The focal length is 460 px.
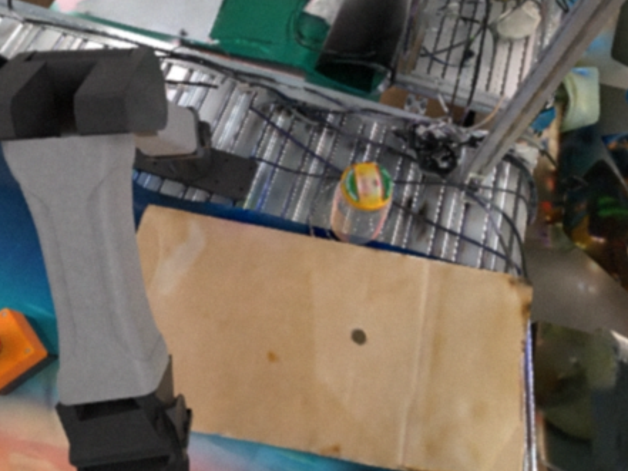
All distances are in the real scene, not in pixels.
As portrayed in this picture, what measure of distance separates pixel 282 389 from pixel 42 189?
1.376 ft

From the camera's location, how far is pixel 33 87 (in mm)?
303

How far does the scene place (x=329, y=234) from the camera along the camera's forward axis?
708 millimetres

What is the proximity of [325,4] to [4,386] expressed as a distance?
2.732 feet

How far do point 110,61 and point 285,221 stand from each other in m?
0.417

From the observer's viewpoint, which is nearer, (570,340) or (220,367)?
(220,367)

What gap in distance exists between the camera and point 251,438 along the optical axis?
0.595m

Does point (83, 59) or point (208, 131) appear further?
point (208, 131)

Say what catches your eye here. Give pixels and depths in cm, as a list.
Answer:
- orange button box (6, 355): 57.3 cm
- clear jar (356, 225): 63.2 cm

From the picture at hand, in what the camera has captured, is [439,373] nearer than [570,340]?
Yes

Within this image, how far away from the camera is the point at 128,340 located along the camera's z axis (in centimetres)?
32.1

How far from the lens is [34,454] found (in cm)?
59.3

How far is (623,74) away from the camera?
1.466 m

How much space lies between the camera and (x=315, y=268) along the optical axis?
67.7cm

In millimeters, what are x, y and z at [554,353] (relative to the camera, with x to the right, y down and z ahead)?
(421, 206, 786)

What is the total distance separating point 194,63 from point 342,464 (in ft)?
2.180

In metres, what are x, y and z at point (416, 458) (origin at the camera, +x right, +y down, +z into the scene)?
(0.131, 0.284, 0.584)

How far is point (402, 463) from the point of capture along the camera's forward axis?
1.916 feet
